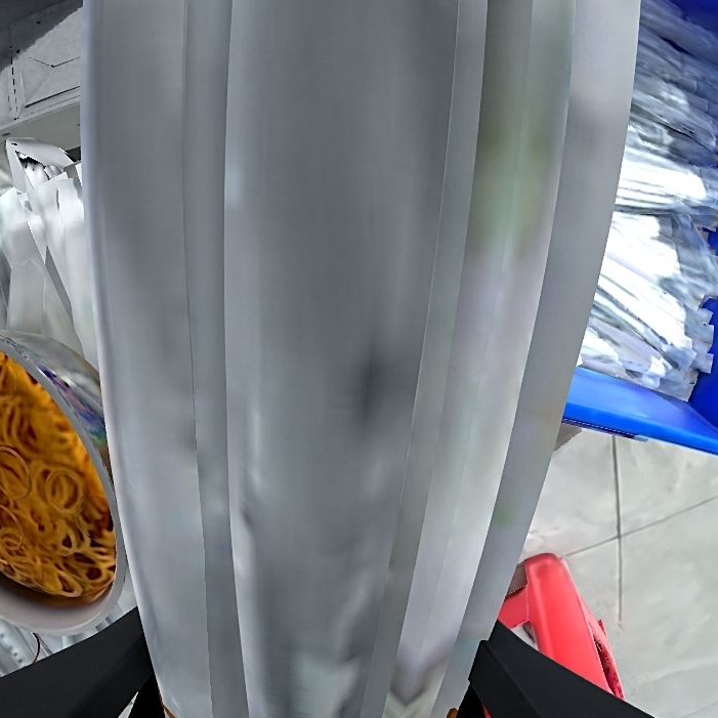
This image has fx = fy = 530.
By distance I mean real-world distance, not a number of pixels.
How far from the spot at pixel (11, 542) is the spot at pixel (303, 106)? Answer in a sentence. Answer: The spot at pixel (303, 106) and the spot at pixel (11, 542) sit about 21.6 centimeters from each other.
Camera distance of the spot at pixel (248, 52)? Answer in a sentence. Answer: The distance between the camera and the spot at pixel (248, 52) comes out to 3.6 centimeters.
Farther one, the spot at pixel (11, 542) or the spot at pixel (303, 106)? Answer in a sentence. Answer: In terms of distance to the camera, between the spot at pixel (11, 542) and the spot at pixel (303, 106) the larger belongs to the spot at pixel (11, 542).
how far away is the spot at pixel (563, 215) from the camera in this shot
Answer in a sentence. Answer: From the lens, the spot at pixel (563, 215) is about 5.7 centimeters away.
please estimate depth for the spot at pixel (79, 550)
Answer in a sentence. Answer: Seen from the camera, the spot at pixel (79, 550) lies at a depth of 17.1 centimeters.
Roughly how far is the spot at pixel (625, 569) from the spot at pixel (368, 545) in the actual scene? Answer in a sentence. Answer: Taking depth into account, the spot at pixel (625, 569) and the spot at pixel (368, 545) are 95.8 centimeters apart.
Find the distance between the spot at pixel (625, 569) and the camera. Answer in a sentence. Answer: The distance between the lens and the spot at pixel (625, 569) is 80.2 centimeters.
